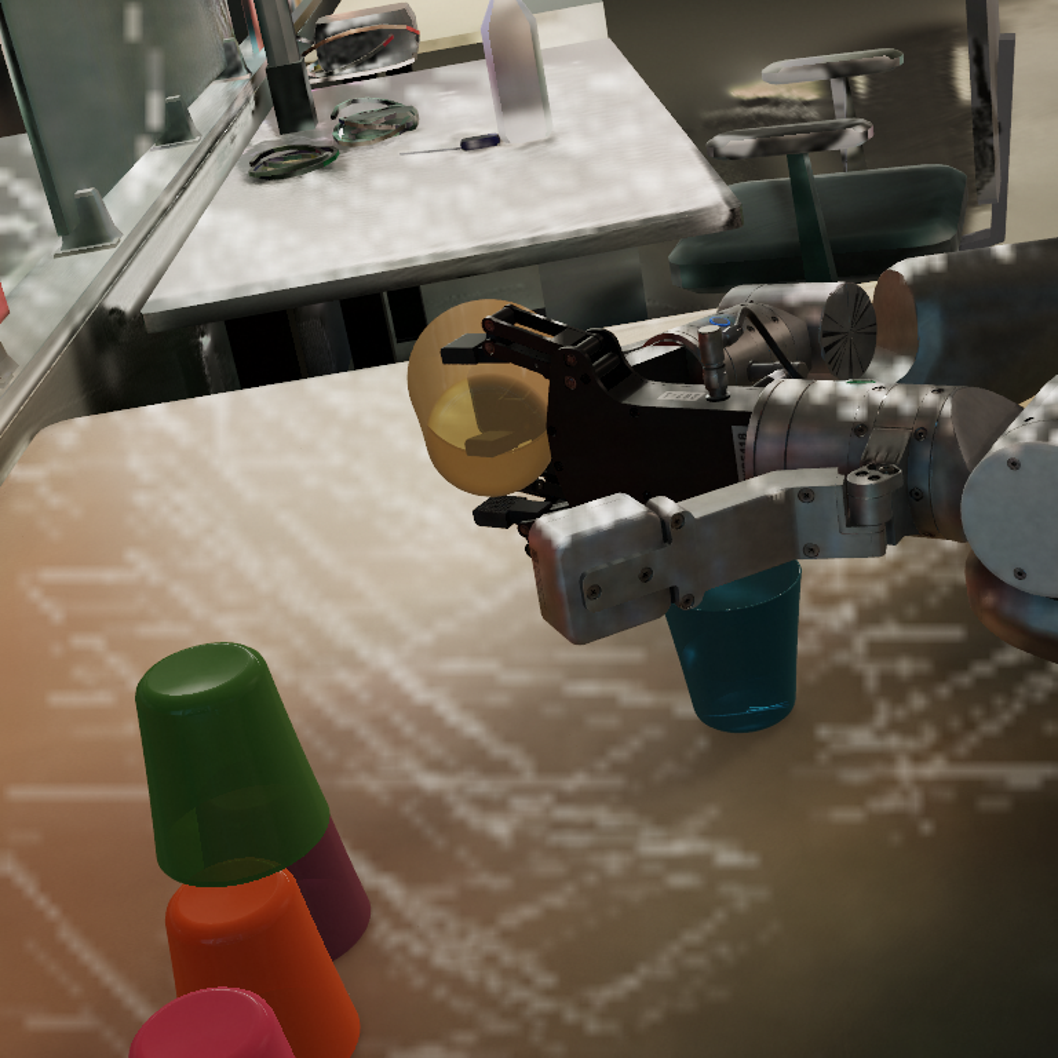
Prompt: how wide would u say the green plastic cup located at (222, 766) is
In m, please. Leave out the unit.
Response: 0.068

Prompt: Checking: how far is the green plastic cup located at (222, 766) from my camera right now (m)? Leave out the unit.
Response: 0.694

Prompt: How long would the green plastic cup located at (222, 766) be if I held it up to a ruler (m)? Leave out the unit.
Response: 0.104

